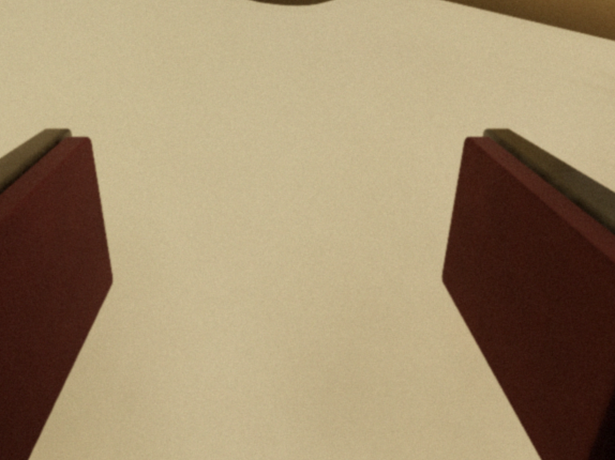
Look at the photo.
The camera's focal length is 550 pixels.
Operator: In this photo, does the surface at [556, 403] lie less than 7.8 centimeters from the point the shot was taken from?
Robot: yes
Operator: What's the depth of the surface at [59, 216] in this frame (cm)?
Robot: ~6.2 centimeters
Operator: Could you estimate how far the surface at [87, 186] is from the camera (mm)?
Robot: ~72 millimeters
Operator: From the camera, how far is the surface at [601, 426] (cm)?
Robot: ~4.6 centimeters
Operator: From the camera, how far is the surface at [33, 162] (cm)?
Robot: ~6.3 centimeters
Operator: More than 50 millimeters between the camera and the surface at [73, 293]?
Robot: yes
